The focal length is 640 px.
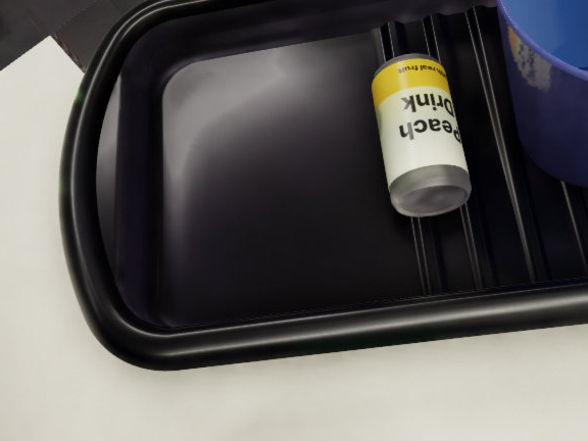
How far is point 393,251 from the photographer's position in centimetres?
22.7

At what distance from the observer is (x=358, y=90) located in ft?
0.839

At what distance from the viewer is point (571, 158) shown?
19.9 centimetres

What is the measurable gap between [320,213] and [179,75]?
0.306 ft

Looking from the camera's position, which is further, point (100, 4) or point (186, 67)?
point (100, 4)

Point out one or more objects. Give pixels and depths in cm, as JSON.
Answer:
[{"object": "small can", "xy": [432, 137], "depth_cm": 21.1}]

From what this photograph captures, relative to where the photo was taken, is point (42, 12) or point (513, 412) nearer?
point (513, 412)

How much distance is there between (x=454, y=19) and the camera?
0.259 m

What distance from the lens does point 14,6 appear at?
0.377m

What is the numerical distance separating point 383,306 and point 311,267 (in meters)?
0.045

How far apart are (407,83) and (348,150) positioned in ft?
0.122

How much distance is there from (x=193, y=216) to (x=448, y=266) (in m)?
0.098

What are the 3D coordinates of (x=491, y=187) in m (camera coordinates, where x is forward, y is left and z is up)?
(0.229, -0.071, 0.012)

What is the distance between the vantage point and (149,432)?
0.725 feet

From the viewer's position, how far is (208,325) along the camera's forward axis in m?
0.200

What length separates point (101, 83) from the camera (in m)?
0.245

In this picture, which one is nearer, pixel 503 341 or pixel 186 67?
pixel 503 341

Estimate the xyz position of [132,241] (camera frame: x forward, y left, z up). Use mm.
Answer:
(230, 58, -8)
